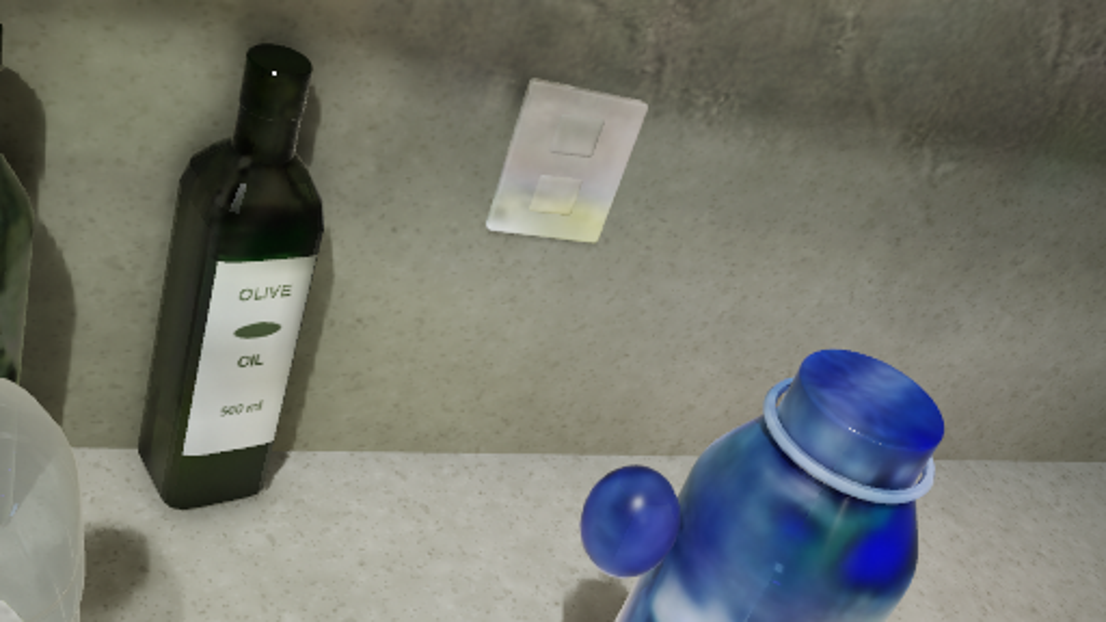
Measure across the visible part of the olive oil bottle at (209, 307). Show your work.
True size ≈ 7.5 cm
Opposite edges: (160, 299), (301, 322)
Size in the image = √((301 − 160)² + (322 − 299)²) = 143 px
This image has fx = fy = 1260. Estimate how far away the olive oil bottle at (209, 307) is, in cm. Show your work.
Depth = focal length × true size ÷ size in the image = 1260 × 7.5 ÷ 143 = 66.1 cm
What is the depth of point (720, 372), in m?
0.83
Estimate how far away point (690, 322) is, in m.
0.80
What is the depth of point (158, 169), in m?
0.62
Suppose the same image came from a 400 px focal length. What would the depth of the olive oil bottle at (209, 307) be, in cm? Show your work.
Depth = focal length × true size ÷ size in the image = 400 × 7.5 ÷ 143 = 21.0 cm
